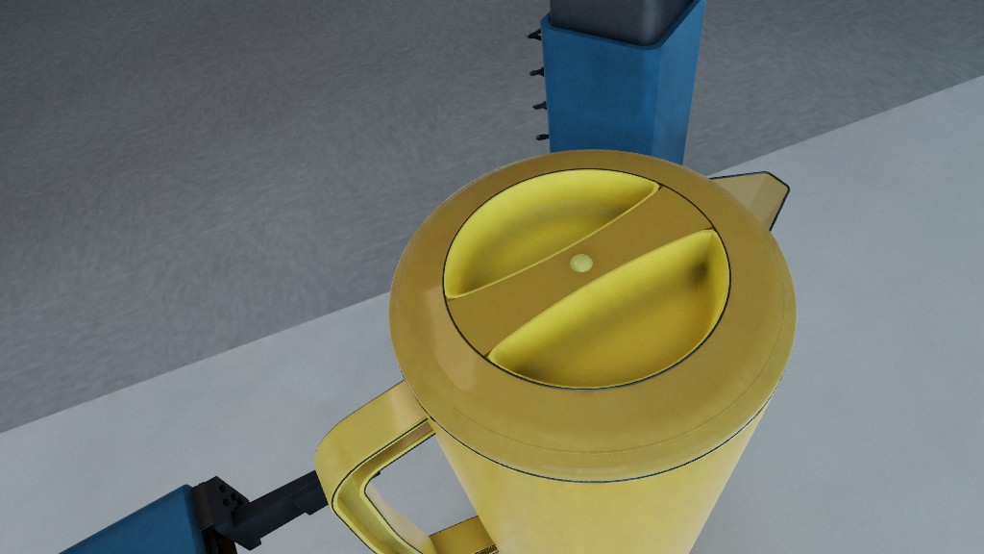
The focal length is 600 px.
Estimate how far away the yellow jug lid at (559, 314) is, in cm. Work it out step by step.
Actual size ≈ 14.0 cm
Opposite edges: (388, 314), (797, 314)
Size in pixels = 797 − 388 = 409 px
Distance = focal length × actual size ÷ size in pixels = 600 × 14.0 ÷ 409 = 20.5 cm
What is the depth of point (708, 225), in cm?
22.1
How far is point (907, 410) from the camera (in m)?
0.439
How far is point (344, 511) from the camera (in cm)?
23.2
